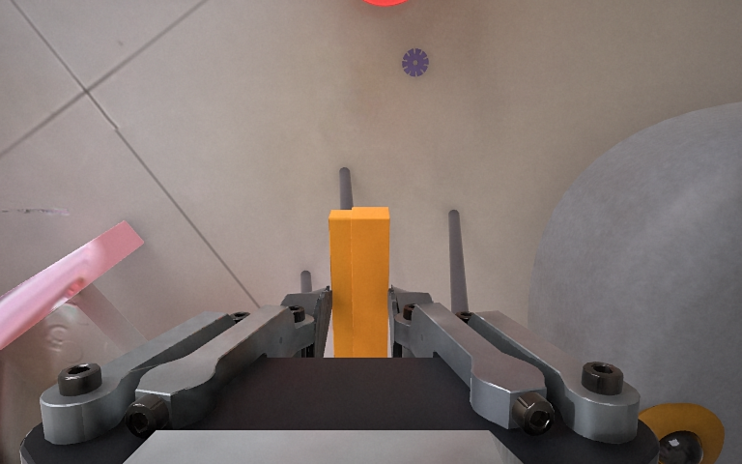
side-to-side offset of the stool at 456,256 from fingertips
(in inches) Use signs: + is left.
-3.8
How far is the stool at 456,256 beyond where the jaws currently end, along the gripper axis (inches)?
12.0
